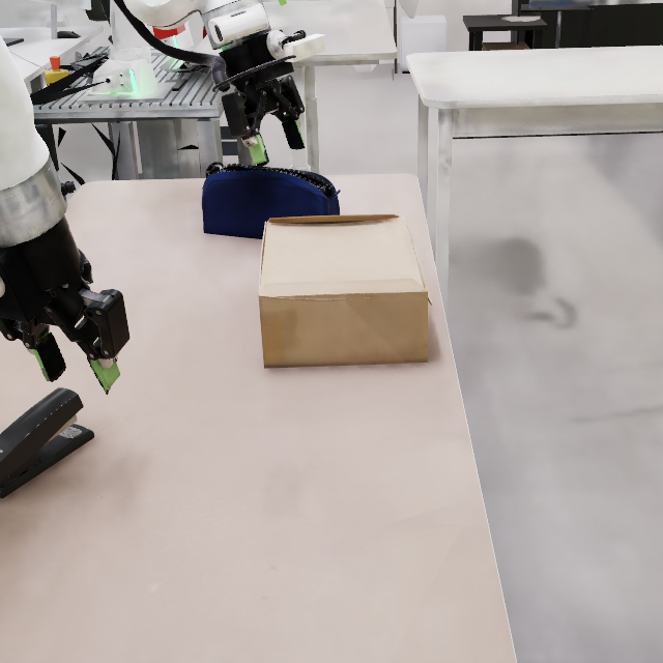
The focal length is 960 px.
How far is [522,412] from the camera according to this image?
8.698 feet

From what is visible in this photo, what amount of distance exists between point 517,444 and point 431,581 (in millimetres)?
1811

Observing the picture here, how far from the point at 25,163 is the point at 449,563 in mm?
454

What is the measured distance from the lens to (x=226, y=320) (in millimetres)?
1187

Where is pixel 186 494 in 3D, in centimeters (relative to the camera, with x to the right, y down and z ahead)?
(-13.0, 14.6, 85.9)

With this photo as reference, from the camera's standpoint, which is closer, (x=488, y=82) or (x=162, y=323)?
(x=162, y=323)

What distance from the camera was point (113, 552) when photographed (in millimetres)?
789

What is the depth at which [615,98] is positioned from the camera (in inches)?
85.63

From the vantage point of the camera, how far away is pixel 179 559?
77.9 cm

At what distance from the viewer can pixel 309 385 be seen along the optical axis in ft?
3.386

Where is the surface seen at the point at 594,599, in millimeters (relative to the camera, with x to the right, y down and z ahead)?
(542, 553, 1978)

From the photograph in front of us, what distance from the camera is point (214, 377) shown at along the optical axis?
41.55 inches

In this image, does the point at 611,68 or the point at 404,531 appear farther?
the point at 611,68

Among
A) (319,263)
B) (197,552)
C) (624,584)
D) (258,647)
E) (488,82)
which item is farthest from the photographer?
(488,82)

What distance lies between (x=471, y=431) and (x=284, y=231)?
1478 mm

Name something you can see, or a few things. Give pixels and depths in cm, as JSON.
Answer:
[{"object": "brown cardboard box", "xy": [342, 296], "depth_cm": 103.4}, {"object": "black stapler", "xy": [46, 447], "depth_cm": 91.9}]

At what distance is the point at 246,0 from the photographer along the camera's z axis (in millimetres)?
1308

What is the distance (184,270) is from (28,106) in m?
0.619
